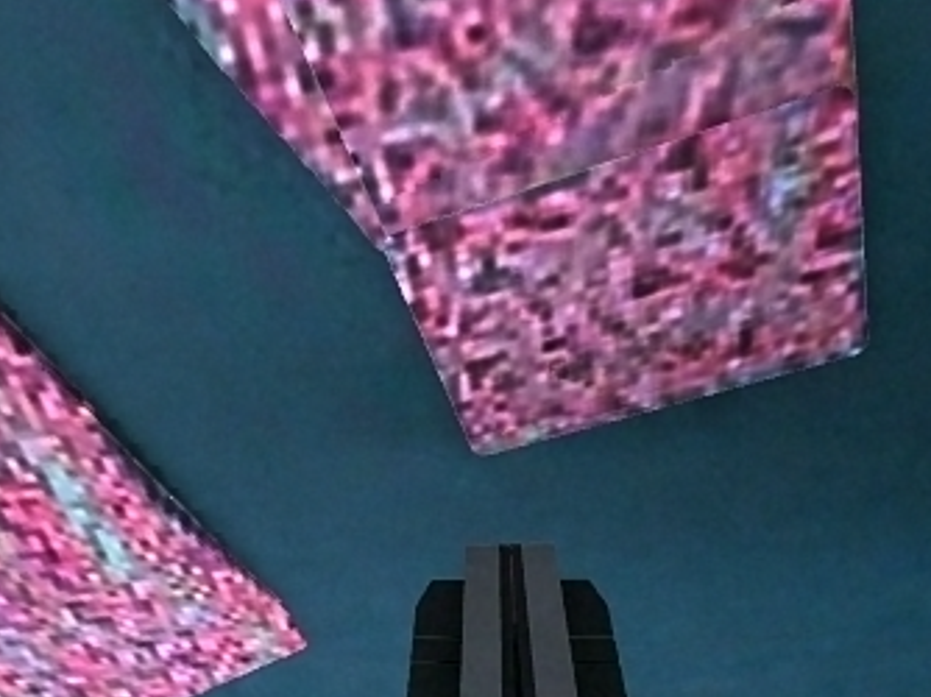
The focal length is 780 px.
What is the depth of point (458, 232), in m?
0.145
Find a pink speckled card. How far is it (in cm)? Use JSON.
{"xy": [544, 313], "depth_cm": 15.5}
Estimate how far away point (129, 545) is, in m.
0.188
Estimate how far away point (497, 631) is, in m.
0.103
